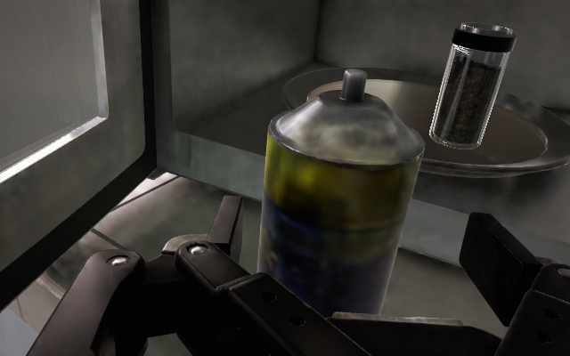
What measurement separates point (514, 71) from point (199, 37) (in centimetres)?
39.4

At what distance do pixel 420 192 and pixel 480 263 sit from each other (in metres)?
0.17

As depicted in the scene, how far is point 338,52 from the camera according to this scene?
2.018 ft

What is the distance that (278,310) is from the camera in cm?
8.6

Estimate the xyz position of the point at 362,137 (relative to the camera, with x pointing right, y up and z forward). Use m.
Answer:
(0.025, 0.013, 0.140)

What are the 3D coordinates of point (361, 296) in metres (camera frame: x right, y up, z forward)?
(0.029, -0.045, 0.164)

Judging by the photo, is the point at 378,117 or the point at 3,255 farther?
the point at 3,255

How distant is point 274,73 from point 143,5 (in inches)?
9.07

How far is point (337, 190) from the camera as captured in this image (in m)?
0.14

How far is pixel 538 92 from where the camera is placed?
533 mm

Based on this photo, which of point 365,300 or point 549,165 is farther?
point 549,165

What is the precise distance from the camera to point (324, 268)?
15.4 centimetres

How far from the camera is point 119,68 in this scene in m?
0.30

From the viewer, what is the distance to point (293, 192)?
5.78 inches

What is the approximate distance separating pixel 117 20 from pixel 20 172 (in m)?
0.12

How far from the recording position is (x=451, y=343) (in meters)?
0.09

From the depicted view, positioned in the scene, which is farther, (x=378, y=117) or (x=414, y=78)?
(x=414, y=78)
